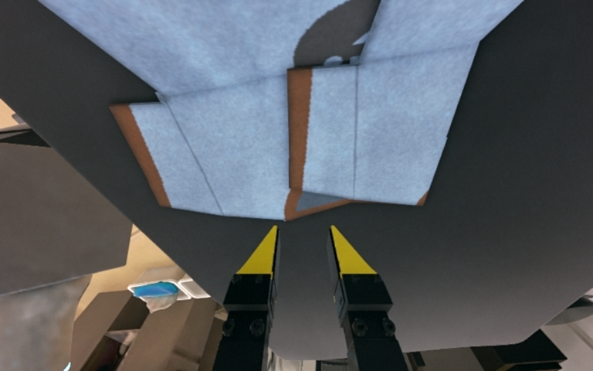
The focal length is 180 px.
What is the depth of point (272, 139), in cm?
16.3
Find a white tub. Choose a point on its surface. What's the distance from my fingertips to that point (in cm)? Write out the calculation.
Where the fingertips would meet: at (303, 236), depth ~ 12.7 cm
White tub: at (165, 286), depth ~ 142.7 cm
Ahead = object depth - fingertip depth = 142.7 - 12.7 = 130.0 cm
Right of the fingertips ~ -103.5 cm
Down from the fingertips ~ 75.8 cm
Total distance = sqrt(ahead**2 + right**2 + down**2) = sqrt(130.0**2 + (-103.5)**2 + 75.8**2) = 182.6 cm
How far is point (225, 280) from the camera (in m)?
0.307
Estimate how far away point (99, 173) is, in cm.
18.7
